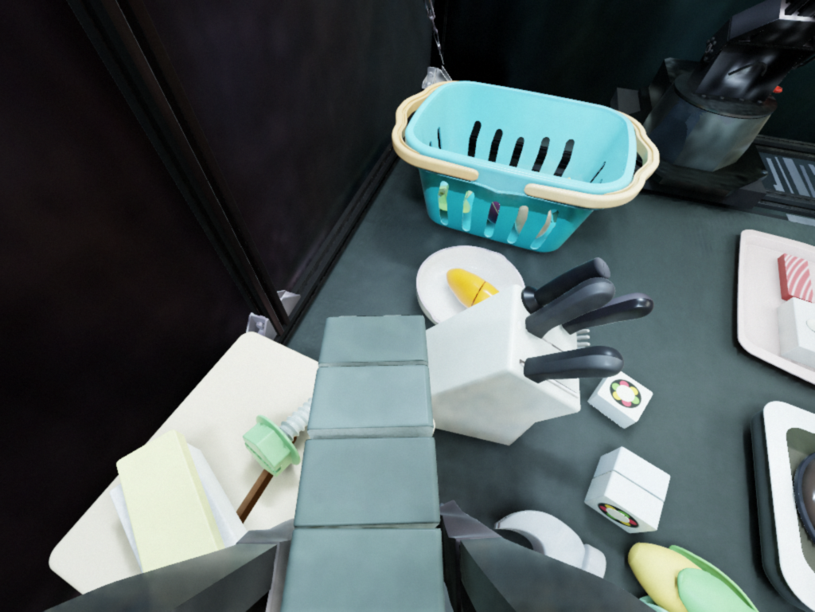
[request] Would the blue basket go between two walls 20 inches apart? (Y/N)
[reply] Y
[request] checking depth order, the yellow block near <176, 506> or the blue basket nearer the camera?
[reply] Comparing how far the yellow block near <176, 506> and the blue basket are from the camera, the nearer is the yellow block.
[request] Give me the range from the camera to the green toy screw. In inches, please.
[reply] The range from the camera to the green toy screw is 6.9 inches.
